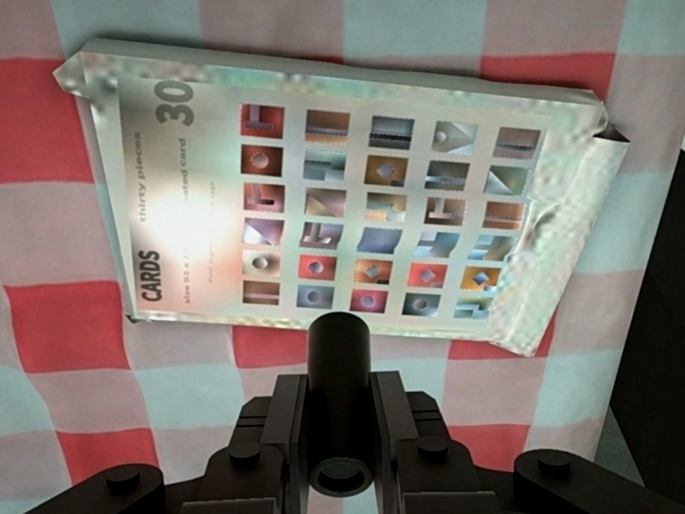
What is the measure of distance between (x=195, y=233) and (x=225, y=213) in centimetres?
1.3

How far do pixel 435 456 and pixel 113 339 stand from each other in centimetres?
18.3

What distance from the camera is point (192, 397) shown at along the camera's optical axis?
286 mm

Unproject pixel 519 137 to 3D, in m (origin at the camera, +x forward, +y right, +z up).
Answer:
(0.205, 0.053, 0.036)

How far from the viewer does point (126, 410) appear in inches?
11.39

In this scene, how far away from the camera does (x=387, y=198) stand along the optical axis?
217 millimetres

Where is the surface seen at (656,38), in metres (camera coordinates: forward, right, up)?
(0.201, 0.092, 0.064)

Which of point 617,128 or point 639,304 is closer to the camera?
point 617,128

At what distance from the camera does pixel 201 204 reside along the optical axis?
0.712 feet

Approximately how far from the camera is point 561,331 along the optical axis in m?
0.267

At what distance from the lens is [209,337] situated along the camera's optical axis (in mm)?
264

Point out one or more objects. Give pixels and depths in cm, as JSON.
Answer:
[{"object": "white card box", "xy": [368, 164], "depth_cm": 21.0}, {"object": "black cap", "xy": [347, 435], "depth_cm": 14.4}]

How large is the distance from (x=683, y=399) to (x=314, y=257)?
357 millimetres

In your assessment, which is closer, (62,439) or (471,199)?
(471,199)

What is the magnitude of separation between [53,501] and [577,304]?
0.205 meters

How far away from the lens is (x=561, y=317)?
26.3 centimetres

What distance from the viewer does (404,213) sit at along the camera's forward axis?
0.725 ft

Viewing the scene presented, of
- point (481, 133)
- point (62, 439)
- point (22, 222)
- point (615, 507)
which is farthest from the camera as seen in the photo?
point (62, 439)
